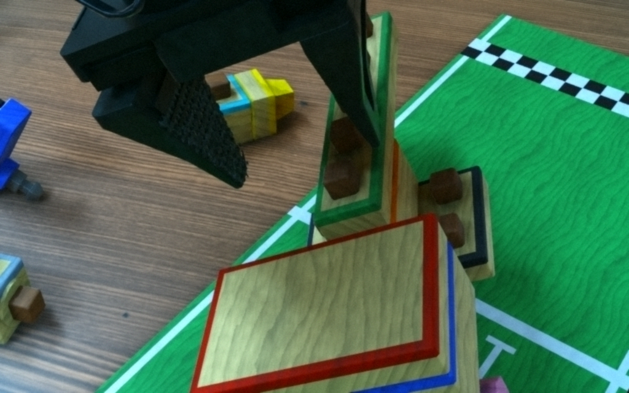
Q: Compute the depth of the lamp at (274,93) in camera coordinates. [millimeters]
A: Close to 520 mm.
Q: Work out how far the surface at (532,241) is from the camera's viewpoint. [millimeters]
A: I'd estimate 458 mm.
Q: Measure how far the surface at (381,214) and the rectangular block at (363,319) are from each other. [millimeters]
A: About 81 mm.
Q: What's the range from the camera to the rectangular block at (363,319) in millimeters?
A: Its depth is about 290 mm.
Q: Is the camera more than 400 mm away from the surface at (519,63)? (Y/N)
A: Y
